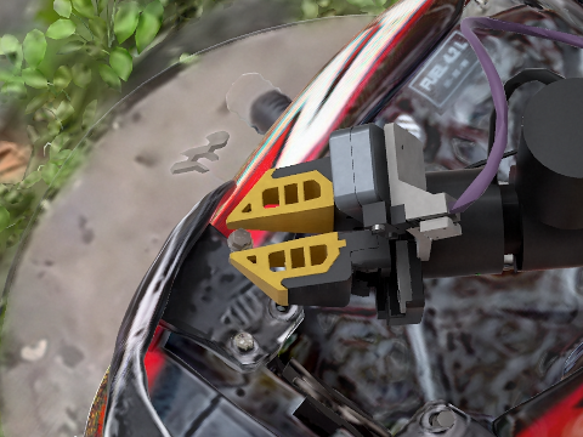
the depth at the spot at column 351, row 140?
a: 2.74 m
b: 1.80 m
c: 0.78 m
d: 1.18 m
d
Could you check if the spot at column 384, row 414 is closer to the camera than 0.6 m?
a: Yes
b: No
b
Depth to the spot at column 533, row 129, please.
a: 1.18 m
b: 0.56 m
a
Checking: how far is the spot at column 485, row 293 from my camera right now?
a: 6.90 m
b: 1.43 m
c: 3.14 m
b
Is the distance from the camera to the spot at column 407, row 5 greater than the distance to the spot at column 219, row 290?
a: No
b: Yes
b
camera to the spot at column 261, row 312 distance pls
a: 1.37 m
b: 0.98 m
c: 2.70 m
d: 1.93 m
a
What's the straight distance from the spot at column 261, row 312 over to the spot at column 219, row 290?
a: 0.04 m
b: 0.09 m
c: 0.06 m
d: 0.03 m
d
